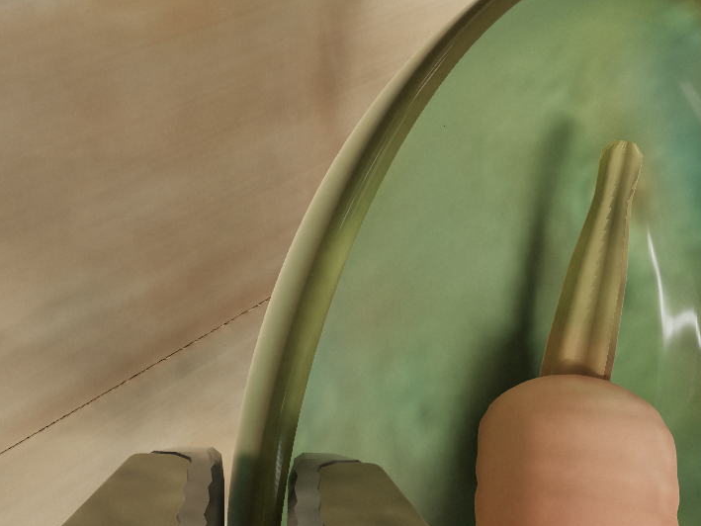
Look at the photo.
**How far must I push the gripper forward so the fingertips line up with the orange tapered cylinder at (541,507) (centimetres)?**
2.7 cm.

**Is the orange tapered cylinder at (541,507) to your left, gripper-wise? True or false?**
False.

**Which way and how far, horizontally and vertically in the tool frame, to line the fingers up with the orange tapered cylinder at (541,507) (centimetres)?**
Right by 5.8 cm and down by 1.4 cm.

